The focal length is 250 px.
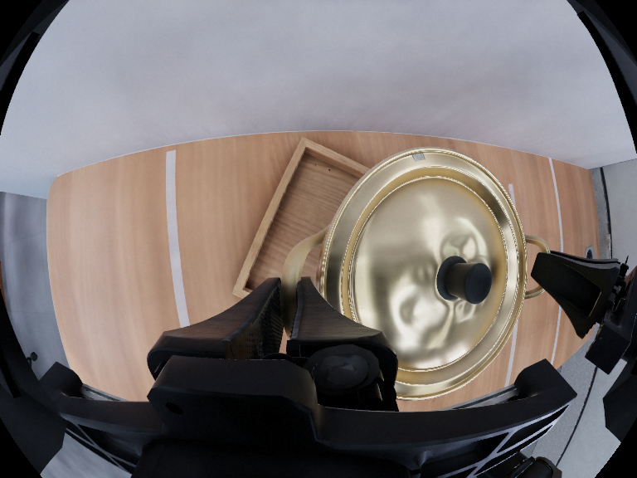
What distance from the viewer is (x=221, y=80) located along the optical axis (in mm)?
142

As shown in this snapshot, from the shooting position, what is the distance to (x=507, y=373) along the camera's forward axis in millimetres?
288

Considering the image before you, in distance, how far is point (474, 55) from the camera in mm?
114

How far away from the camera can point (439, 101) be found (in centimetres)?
18.7

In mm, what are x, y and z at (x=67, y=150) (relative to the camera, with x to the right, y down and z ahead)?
(-266, -94, 159)

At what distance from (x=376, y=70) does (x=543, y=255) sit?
0.611 feet

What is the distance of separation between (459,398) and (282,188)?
0.37 meters

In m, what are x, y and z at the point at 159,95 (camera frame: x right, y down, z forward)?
(-0.117, -0.106, 0.138)

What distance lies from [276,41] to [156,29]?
69mm

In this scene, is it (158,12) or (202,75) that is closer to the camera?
(158,12)

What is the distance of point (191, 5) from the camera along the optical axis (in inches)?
2.77

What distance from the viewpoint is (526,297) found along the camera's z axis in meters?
0.15

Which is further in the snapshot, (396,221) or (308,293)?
(396,221)

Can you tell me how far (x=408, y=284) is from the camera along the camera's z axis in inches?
5.33

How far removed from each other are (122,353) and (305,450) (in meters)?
0.32

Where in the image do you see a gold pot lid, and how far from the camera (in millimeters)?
(409,260), 136 millimeters

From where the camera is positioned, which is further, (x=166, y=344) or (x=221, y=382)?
(x=166, y=344)

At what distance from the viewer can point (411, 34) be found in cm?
10.5
